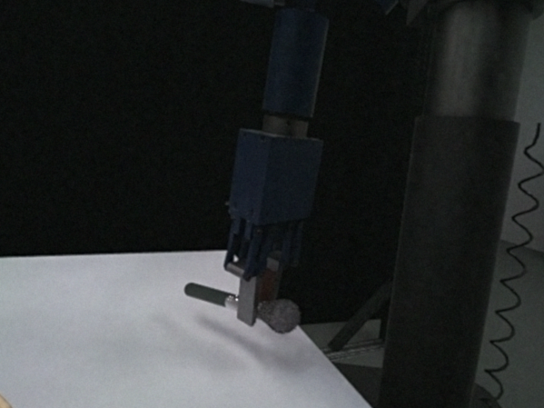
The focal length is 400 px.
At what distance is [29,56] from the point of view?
4.598 feet

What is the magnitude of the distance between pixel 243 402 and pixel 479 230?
440mm

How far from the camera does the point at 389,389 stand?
27.68 inches

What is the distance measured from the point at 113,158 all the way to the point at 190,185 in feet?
1.021

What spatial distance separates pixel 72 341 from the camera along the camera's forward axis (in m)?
0.438

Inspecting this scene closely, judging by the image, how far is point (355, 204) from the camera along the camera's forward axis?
6.414 ft

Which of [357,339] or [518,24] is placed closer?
[518,24]

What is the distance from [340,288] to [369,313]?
0.264 metres

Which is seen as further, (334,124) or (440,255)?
(334,124)

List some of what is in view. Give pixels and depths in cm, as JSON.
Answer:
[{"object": "thick black makeup brush", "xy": [276, 316], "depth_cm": 39.6}]

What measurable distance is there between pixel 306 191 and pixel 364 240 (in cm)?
167.1

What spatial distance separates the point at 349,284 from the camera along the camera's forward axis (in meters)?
2.029

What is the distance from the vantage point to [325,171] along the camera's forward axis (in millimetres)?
1871

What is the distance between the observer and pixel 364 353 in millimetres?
1772

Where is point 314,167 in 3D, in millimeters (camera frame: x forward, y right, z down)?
(404, 44, -37)

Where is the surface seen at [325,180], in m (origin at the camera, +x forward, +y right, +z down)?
(1.882, 0.255, -0.112)

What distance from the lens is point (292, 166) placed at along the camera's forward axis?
1.237 ft

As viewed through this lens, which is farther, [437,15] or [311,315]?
[311,315]
